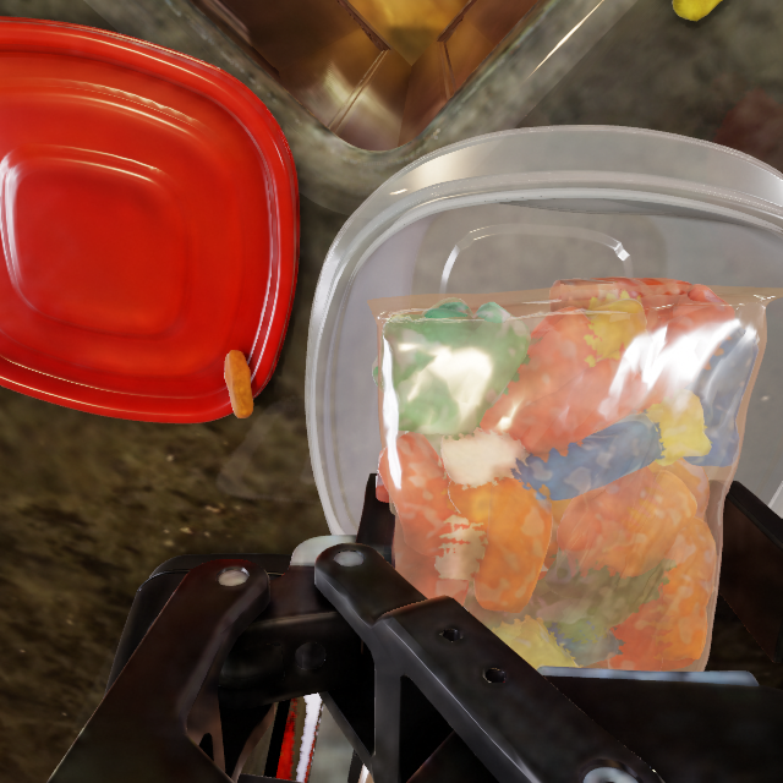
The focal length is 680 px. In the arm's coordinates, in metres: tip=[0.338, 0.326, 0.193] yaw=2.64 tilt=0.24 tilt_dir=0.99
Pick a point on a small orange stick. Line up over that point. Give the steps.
Small orange stick: at (236, 379)
Going straight down, the gripper lands at: (496, 295)
Error right in the image: about -0.107 m
Error up in the image: about -0.034 m
Image right, in the arm's axes = (cos(yaw), sin(yaw)) = (cos(2.64), sin(2.64)) = (-0.877, 0.481)
Image up, in the arm's axes = (-sin(yaw), cos(yaw)) = (-0.481, -0.877)
Move = error right * image right + error up * image up = -0.107 * (-0.877, 0.481) + (-0.034) * (-0.481, -0.877) = (0.110, -0.022) m
New position = tip + move = (0.338, 0.326) + (0.110, -0.022) = (0.448, 0.304) m
Distance to move = sqrt(0.110^2 + (-0.022)^2) = 0.112 m
Lined up already (within 0.02 m)? 0.112 >= 0.02, so no
